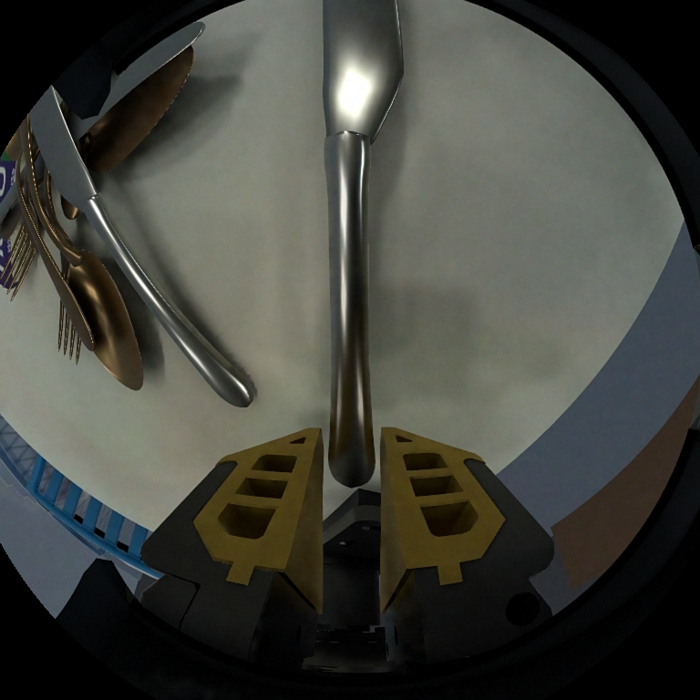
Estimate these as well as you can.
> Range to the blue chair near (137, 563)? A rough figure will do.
0.31 m
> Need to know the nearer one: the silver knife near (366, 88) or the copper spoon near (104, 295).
the silver knife
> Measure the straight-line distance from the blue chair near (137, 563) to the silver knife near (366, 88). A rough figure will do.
0.71 m
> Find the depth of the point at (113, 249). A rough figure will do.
0.07 m
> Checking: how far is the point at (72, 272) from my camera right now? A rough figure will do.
0.08 m
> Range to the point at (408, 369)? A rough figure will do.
0.11 m
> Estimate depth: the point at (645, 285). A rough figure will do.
0.09 m
